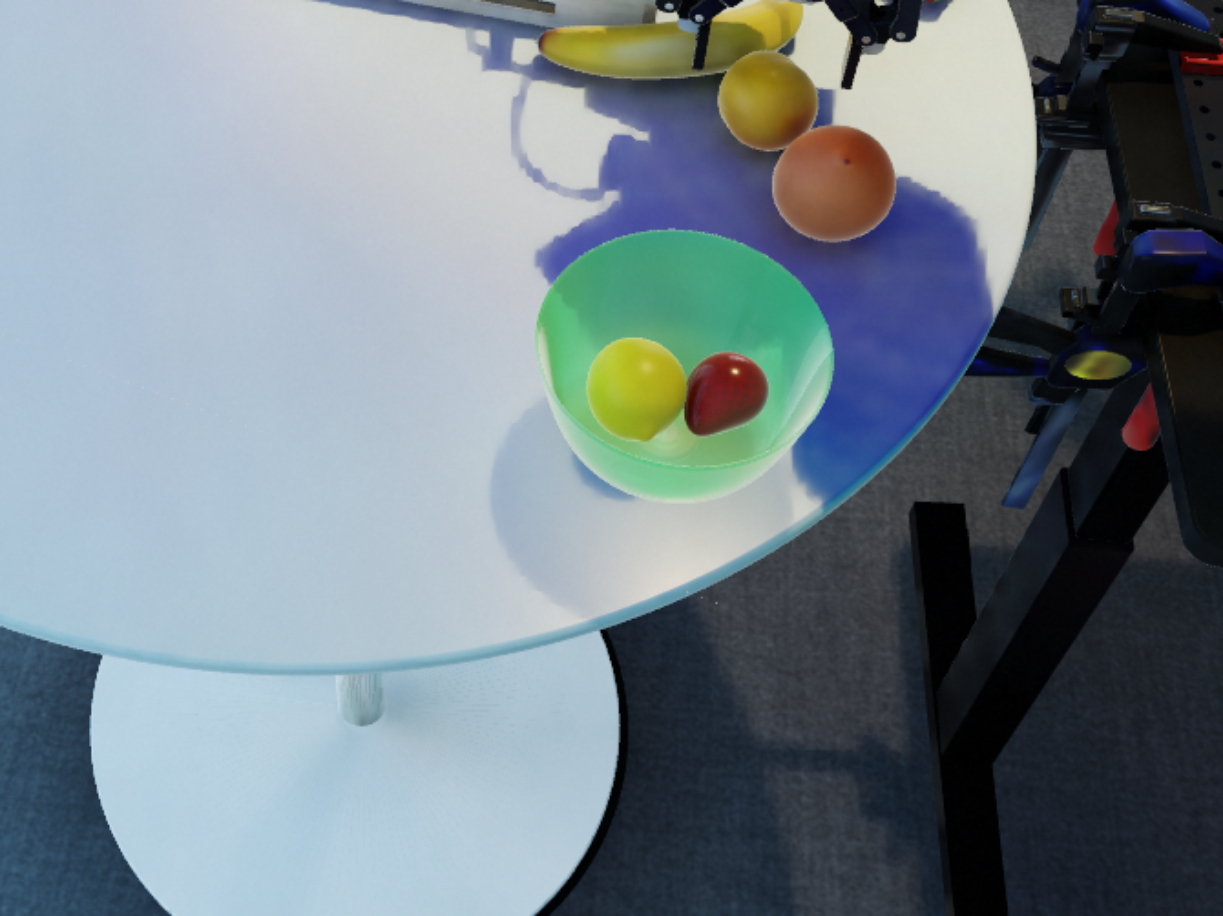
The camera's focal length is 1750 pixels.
width of the orange at <835, 192>?
a: 0.127m b: 0.069m c: 0.038m
-> b: 0.069m
Looking at the picture, what's the actual width of the yellow fruit at <630, 387>?
a: 0.053m b: 0.011m c: 0.005m d: 0.024m
-> a: 0.053m
Which lies at a shorter distance from the camera: the yellow fruit at <630, 387> or the small yellow-orange fruit at <774, 92>?
a: the yellow fruit b: the small yellow-orange fruit
-> a: the yellow fruit
